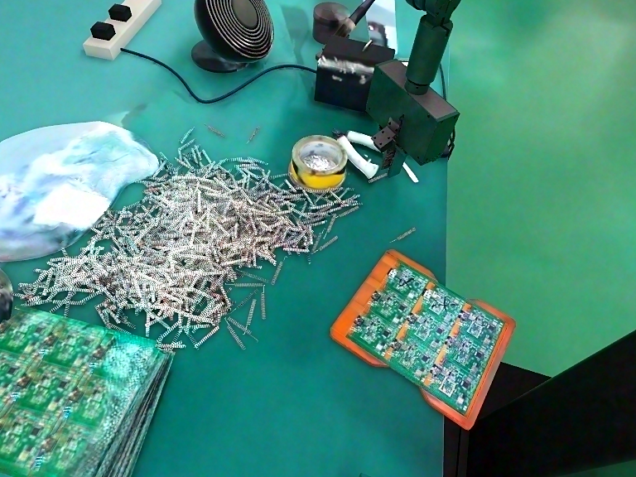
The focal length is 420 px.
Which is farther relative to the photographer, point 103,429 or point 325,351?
point 325,351

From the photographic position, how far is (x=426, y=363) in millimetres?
577

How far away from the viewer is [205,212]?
65.1 centimetres

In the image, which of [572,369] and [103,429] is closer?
[103,429]

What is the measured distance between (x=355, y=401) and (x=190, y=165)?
481 mm

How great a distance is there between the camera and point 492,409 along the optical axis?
0.95 metres

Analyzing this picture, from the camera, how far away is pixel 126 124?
803 millimetres

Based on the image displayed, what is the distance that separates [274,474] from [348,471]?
0.09 meters

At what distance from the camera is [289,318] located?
605 millimetres

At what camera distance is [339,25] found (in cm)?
98.2

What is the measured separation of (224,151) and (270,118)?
129 mm

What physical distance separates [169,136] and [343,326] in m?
0.49

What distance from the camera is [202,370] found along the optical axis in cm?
55.2

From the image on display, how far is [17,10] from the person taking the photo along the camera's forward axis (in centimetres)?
99.1

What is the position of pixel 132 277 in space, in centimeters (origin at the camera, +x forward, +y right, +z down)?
(59.0, -25.9, 5.4)

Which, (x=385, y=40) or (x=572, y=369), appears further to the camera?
(x=385, y=40)

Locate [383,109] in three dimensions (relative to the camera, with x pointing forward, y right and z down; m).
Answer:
(0.687, 0.105, -0.209)
